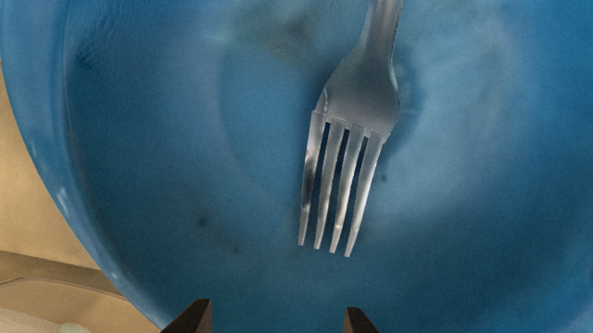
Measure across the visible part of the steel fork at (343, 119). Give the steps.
True size ≈ 2.4 cm
Edges: (315, 110), (389, 135)
Size in the image = √((389 − 315)² + (135 − 110)²) = 78 px
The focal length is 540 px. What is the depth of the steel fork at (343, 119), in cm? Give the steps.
Distance = focal length × true size / size in the image = 540 × 2.4 / 78 = 16.6 cm
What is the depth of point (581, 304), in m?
0.142
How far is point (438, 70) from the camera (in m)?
0.167
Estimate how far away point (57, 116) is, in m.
0.143
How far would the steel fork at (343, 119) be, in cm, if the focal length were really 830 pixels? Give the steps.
Distance = focal length × true size / size in the image = 830 × 2.4 / 78 = 25.5 cm
